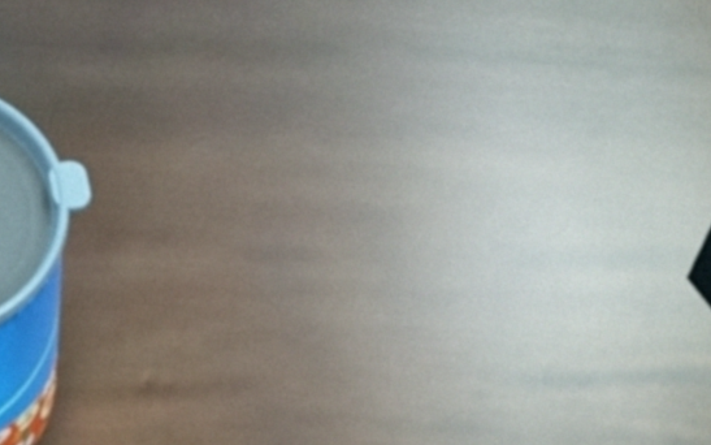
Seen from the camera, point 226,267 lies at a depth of 65.6cm.
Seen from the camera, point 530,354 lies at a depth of 65.4cm.
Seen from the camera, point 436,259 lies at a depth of 66.5cm.
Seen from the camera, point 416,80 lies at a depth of 69.4cm.
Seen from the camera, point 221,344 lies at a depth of 64.4cm.
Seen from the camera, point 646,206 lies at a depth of 68.2cm.
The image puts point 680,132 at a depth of 69.6cm.
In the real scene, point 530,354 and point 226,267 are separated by 8.1cm, point to point.
